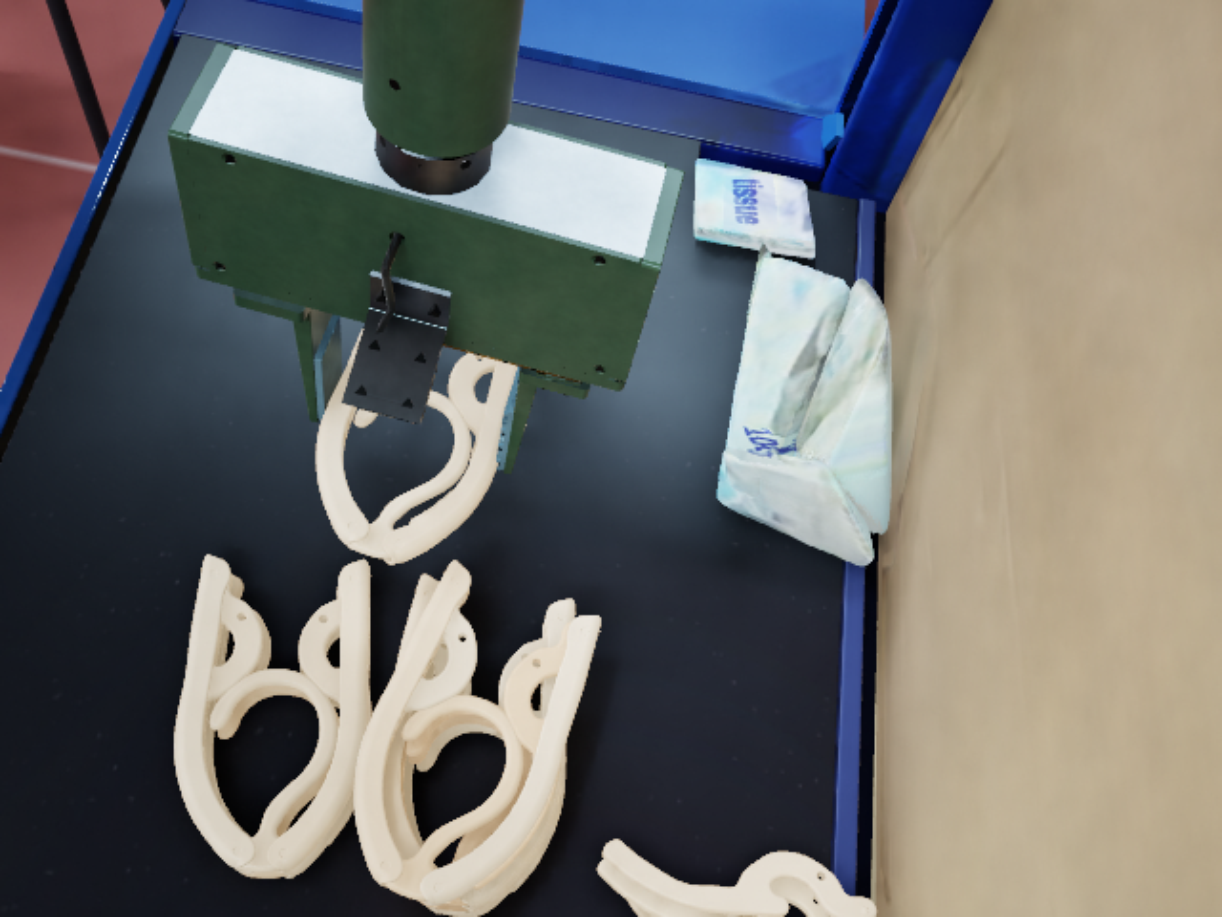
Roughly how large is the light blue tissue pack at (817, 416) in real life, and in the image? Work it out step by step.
Physical span ≈ 12.8 cm
Endpoints: (796, 538), (842, 279)
Span in the image = √((842 - 796)² + (538 - 279)²) = 263 px
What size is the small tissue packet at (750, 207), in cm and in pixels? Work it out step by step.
Physical span ≈ 6.2 cm
Endpoints: (695, 198), (811, 218)
Span in the image = √((811 - 695)² + (218 - 198)²) = 118 px
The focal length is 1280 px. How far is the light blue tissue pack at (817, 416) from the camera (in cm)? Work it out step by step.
Depth = focal length · physical span / span in the image = 1280 · 12.8 / 263 = 62.3 cm
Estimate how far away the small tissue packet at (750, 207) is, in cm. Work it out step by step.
Depth = focal length · physical span / span in the image = 1280 · 6.2 / 118 = 67.3 cm
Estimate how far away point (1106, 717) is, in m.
0.38
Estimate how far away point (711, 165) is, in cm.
68.9
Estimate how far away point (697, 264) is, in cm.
67.9
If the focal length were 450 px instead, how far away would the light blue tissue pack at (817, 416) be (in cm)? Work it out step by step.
Depth = focal length · physical span / span in the image = 450 · 12.8 / 263 = 21.9 cm
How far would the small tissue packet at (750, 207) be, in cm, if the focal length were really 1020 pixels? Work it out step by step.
Depth = focal length · physical span / span in the image = 1020 · 6.2 / 118 = 53.6 cm
